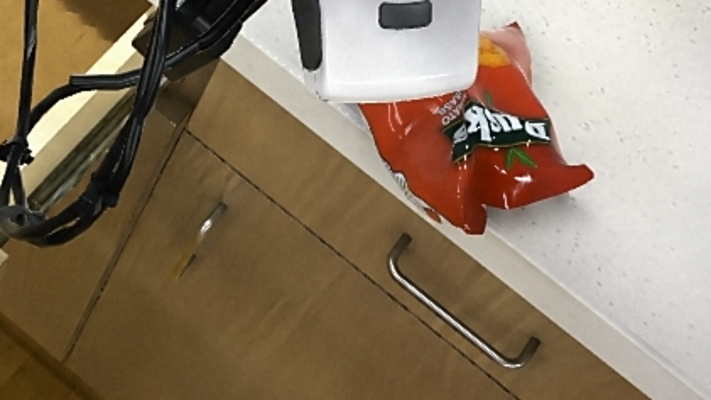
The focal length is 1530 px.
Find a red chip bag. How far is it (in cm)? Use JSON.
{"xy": [502, 144], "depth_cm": 80.7}
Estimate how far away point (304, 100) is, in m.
0.883
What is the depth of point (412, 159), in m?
0.822
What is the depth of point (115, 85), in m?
0.576
